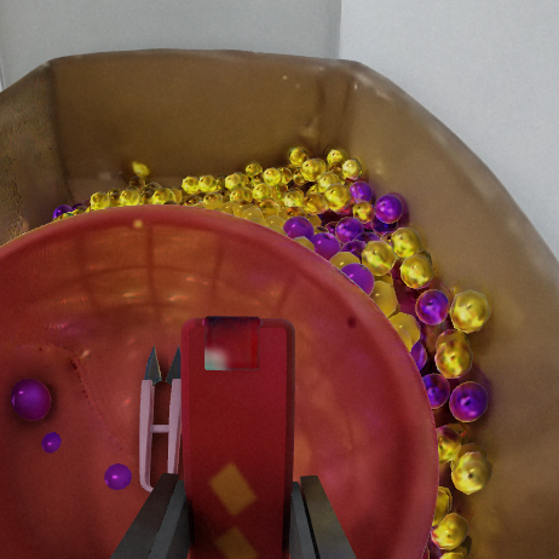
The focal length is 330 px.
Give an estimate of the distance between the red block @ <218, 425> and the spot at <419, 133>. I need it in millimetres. 331 millimetres
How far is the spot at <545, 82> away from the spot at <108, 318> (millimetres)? 375 millimetres
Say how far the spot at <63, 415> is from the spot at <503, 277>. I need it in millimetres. 326 millimetres
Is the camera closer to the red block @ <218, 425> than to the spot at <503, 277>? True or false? true
